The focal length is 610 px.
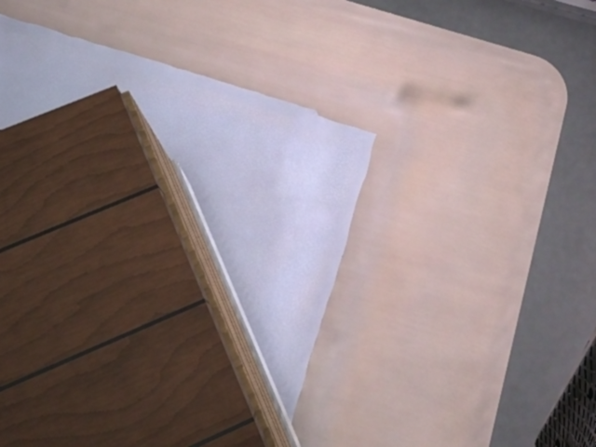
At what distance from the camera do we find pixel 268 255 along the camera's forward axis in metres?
0.308

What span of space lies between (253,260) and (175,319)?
14.2 cm

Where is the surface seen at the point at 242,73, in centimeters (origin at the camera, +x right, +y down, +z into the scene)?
(-3.1, -8.5, 34.9)

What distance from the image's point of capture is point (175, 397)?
0.163 metres

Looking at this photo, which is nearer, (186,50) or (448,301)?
(448,301)

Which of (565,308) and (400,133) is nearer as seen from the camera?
(400,133)

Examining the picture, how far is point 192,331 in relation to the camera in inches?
6.54

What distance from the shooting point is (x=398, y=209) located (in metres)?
0.337

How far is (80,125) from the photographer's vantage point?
0.176 metres

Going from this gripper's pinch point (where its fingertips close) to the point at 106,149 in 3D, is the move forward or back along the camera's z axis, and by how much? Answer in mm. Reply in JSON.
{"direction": "forward", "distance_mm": 42}

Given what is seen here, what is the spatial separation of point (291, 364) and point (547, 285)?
76.7 cm

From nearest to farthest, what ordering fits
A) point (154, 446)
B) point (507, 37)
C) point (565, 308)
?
point (154, 446)
point (565, 308)
point (507, 37)

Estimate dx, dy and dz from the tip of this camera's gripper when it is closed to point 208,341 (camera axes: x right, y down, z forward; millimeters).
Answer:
(-22, 29, 33)

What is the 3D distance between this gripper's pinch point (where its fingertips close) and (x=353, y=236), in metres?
0.203

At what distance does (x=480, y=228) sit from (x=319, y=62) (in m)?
0.130

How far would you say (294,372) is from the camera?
0.304 meters

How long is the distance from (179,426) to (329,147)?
7.70 inches

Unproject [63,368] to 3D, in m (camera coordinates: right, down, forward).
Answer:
(-0.062, 0.038, 0.163)

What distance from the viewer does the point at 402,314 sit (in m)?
0.326

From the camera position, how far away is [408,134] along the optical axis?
1.133 feet

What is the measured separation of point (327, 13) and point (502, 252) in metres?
0.169

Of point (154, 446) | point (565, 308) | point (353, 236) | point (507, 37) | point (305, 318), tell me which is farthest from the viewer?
point (507, 37)

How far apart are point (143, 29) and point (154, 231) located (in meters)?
0.219

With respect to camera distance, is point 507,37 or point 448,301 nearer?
point 448,301

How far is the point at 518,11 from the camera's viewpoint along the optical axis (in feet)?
3.439

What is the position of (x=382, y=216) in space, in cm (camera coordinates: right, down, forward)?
(4.6, -0.4, 33.6)

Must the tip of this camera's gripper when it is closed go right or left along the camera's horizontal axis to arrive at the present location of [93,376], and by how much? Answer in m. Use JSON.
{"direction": "left", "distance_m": 0.052}
